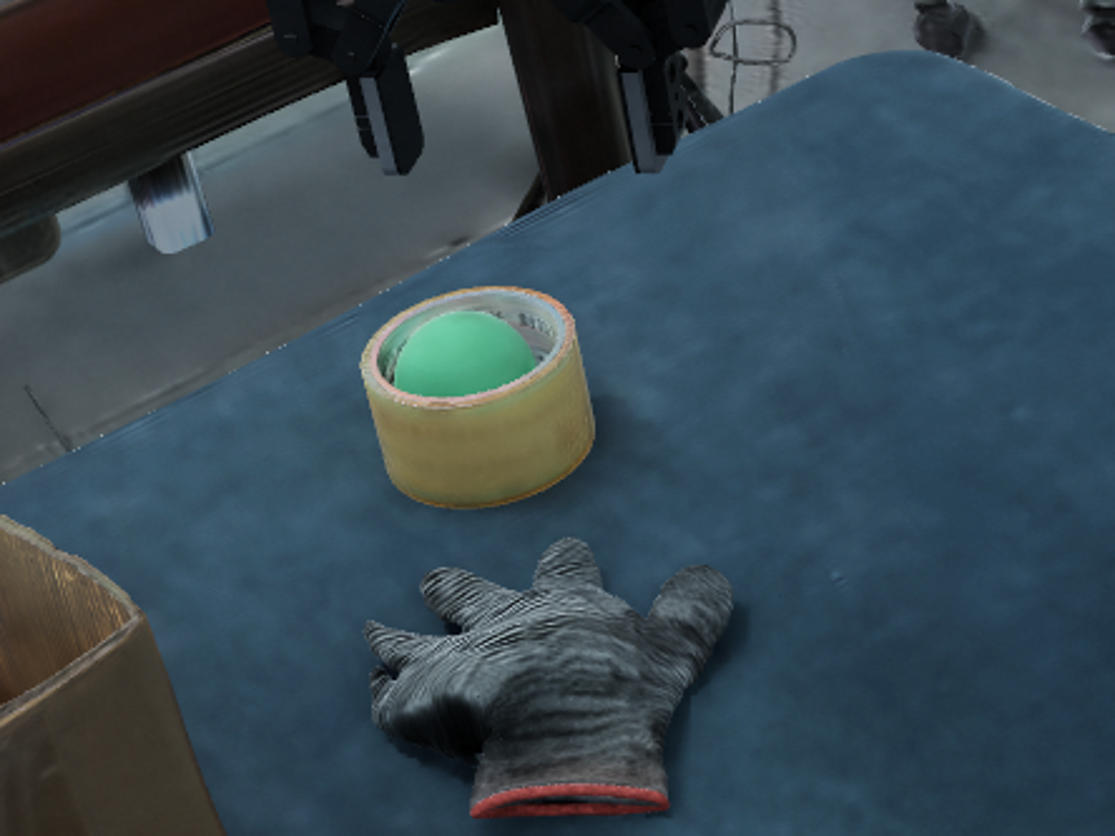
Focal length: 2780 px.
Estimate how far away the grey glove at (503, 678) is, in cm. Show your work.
Real size ≈ 12.6 cm
Edges: (369, 681), (700, 674)
Apparent size = √((700 − 369)² + (681 − 674)²) = 331 px
Distance from the camera = focal length × real size ÷ apparent size = 2780 × 12.6 ÷ 331 = 105.8 cm
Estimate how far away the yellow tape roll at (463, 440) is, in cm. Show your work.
Real size ≈ 8.9 cm
Edges: (374, 424), (584, 371)
Apparent size = √((584 − 374)² + (424 − 371)²) = 217 px
Distance from the camera = focal length × real size ÷ apparent size = 2780 × 8.9 ÷ 217 = 114.0 cm
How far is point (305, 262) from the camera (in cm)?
285.6
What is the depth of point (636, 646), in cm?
101.9
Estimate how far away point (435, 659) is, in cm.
100.8
